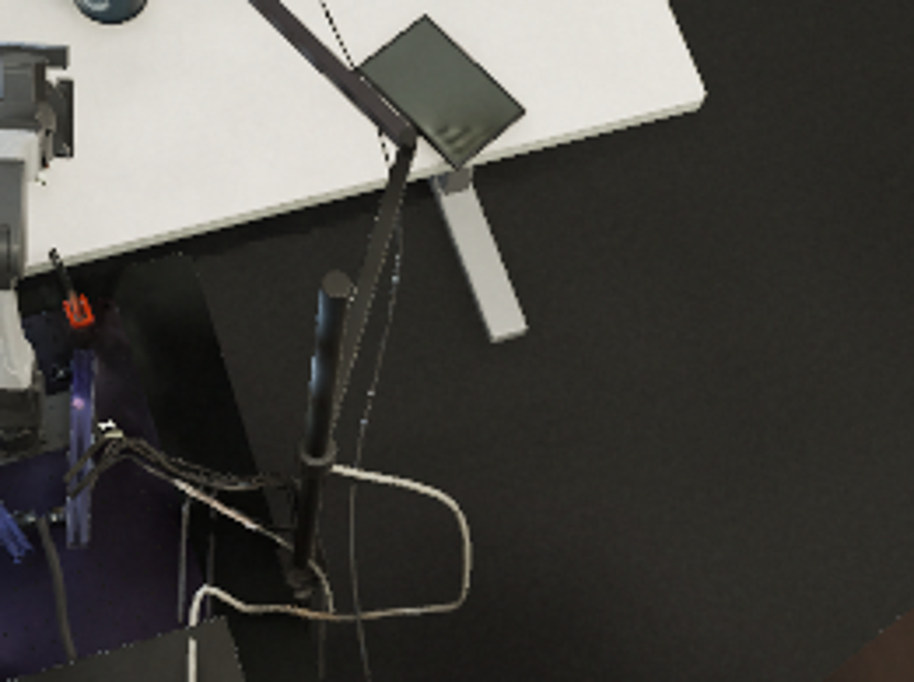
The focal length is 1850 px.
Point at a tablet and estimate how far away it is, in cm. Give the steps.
Location: (421, 78)
Opposite edges: (388, 42), (493, 141)
Span in the image = sqrt((493 - 388)^2 + (141 - 42)^2) = 144 px
True span ≈ 20.5 cm
Distance from the camera = focal length * true span / span in the image = 1850 * 20.5 / 144 = 263.4 cm
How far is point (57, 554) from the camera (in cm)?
224.2
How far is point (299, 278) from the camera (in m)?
3.354
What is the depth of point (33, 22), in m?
2.508
